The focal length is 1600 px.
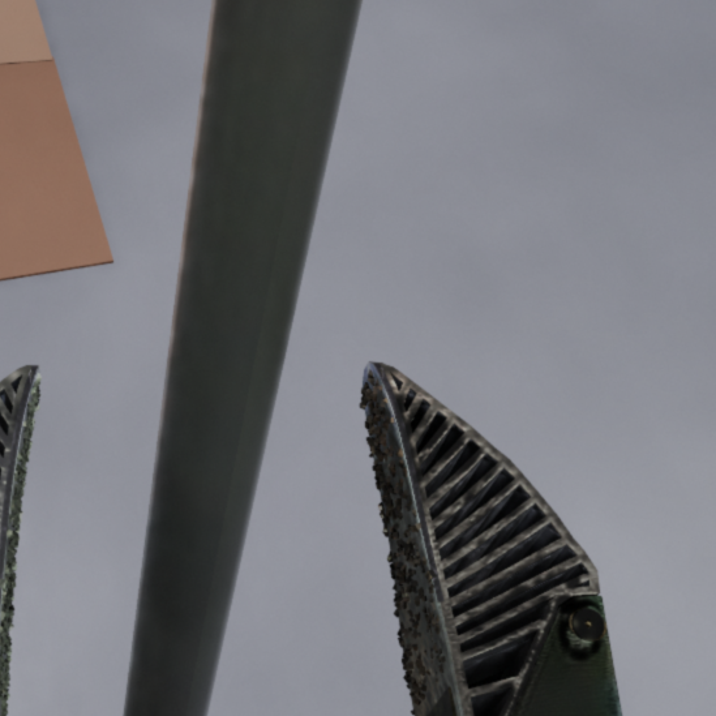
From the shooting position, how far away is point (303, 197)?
0.708ft

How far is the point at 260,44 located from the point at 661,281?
1.897 metres

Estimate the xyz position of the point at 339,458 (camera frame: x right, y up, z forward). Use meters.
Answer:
(-0.021, -0.114, 1.808)

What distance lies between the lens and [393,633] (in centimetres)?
168.5

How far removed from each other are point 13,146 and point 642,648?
3.226ft

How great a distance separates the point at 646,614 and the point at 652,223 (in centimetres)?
58.6

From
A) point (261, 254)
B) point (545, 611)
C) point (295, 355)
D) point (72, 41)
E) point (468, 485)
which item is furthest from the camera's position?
point (72, 41)

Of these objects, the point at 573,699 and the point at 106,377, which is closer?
the point at 573,699

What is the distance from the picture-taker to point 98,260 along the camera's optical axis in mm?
1923

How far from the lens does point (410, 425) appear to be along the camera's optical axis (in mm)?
261

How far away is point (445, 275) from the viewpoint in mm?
1997

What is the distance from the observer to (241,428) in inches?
9.99

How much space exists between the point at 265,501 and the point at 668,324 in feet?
1.912

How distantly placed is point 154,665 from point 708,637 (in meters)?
1.503

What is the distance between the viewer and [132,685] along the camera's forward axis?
33.2cm

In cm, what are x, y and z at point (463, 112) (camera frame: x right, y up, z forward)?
(14.4, 33.3, 217.9)

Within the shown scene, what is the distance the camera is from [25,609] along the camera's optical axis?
64.44 inches

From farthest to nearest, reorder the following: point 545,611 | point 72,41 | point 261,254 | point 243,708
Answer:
point 72,41 > point 243,708 > point 545,611 > point 261,254

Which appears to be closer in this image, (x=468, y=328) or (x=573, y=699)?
(x=573, y=699)

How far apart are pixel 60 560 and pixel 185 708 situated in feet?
4.533

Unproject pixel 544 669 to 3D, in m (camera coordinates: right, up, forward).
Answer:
(0.028, -0.047, 0.241)

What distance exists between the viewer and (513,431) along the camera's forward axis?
6.128ft

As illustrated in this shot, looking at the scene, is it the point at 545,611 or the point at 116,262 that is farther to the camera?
the point at 116,262
